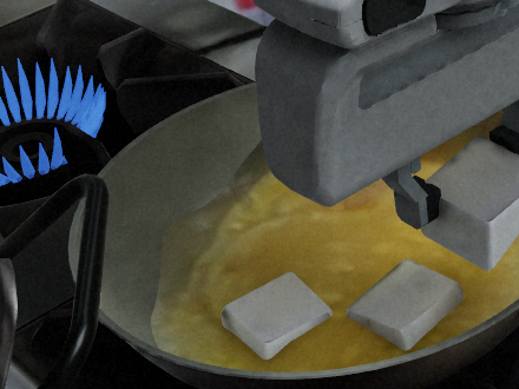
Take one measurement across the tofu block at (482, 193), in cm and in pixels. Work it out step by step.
Physical size ~ 5.8 cm
Edge pixels: (443, 246), (513, 152)
Size in the image = sqrt((513 - 443)**2 + (246 - 152)**2) = 117 px
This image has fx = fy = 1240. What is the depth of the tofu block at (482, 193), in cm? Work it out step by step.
Distance from the camera = focal length * physical size / size in the image = 1240 * 5.8 / 117 = 61.5 cm
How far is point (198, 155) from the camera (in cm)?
78.2
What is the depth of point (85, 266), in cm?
38.5
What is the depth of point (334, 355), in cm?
65.1
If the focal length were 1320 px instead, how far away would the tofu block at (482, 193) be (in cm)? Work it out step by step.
Distance from the camera = focal length * physical size / size in the image = 1320 * 5.8 / 117 = 65.4 cm
